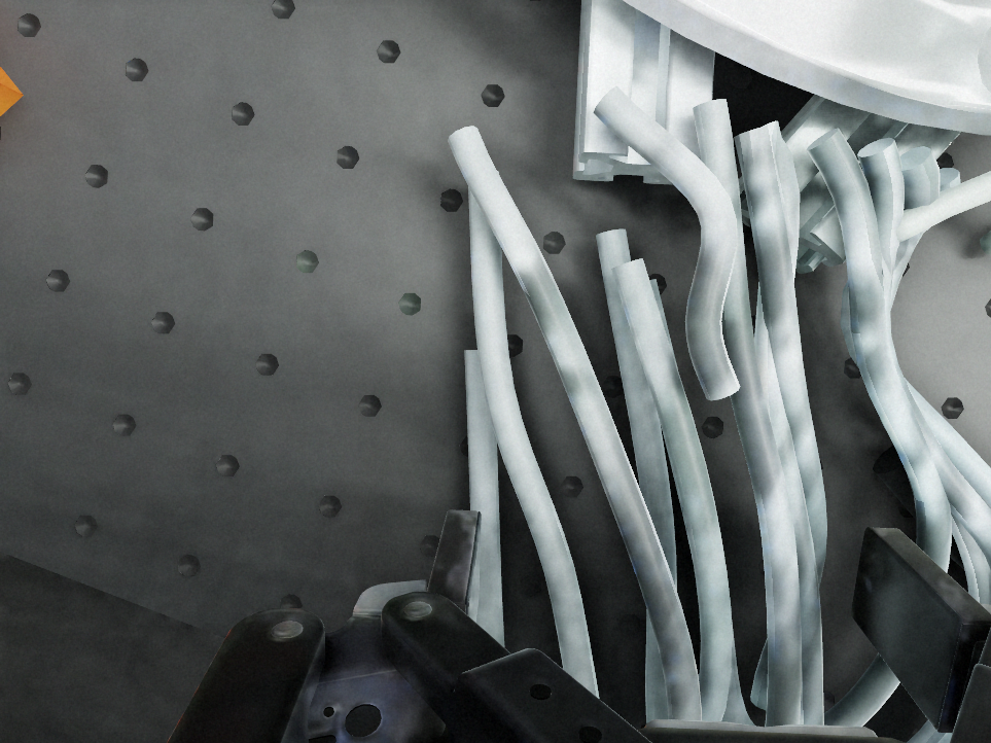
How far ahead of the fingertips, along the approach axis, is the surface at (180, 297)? 1.8 cm
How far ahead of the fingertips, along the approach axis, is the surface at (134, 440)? 1.1 cm
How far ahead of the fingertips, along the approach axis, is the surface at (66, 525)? 0.6 cm
